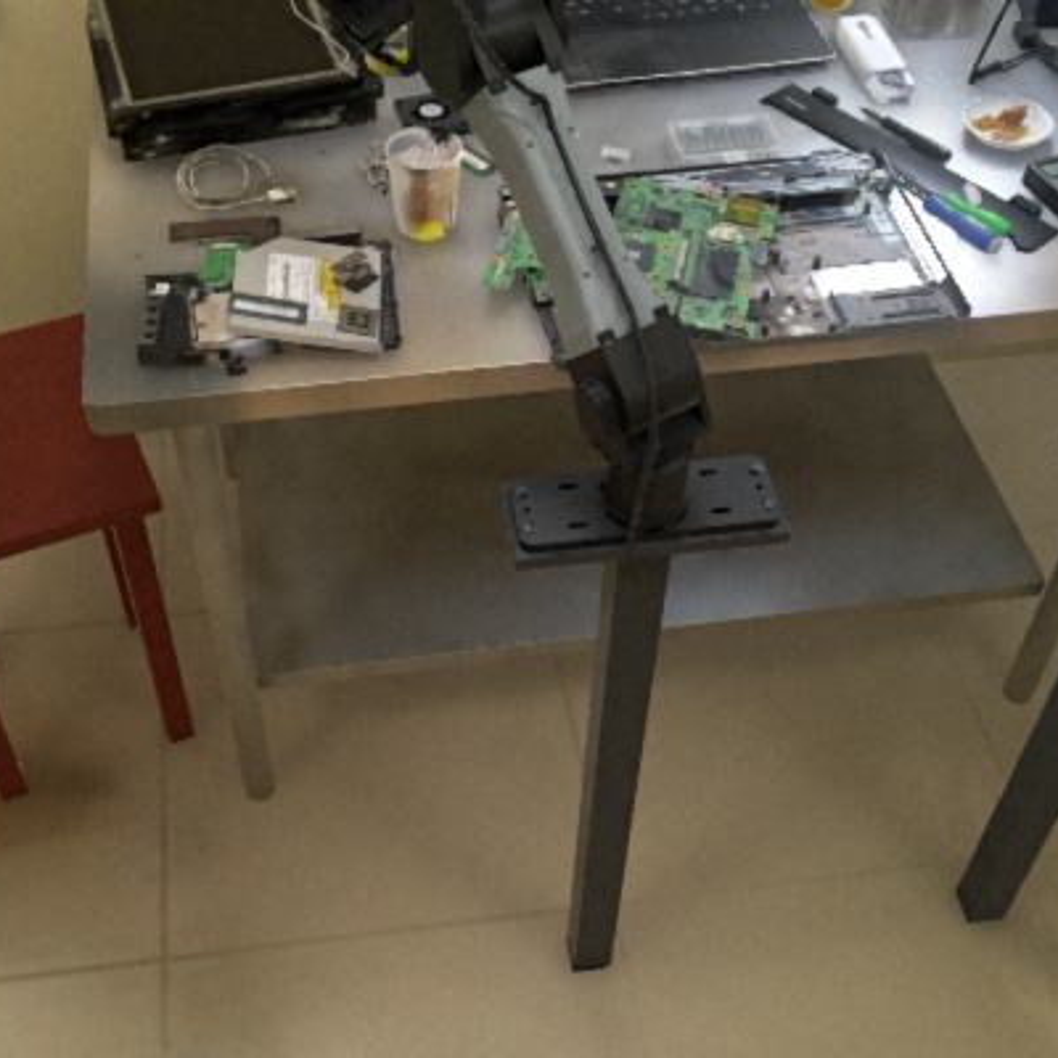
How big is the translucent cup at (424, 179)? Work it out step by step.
True size ≈ 10.3 cm
Edge pixels: (424, 124), (424, 240)
Apparent size = 240 - 124 = 116 px
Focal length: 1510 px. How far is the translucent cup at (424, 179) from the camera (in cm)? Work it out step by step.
Distance = focal length × true size / apparent size = 1510 × 10.3 / 116 = 134.1 cm
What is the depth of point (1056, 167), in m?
1.431
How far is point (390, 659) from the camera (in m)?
1.735
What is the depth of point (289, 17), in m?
1.548
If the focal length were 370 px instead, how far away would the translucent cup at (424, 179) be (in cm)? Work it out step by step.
Distance = focal length × true size / apparent size = 370 × 10.3 / 116 = 32.9 cm
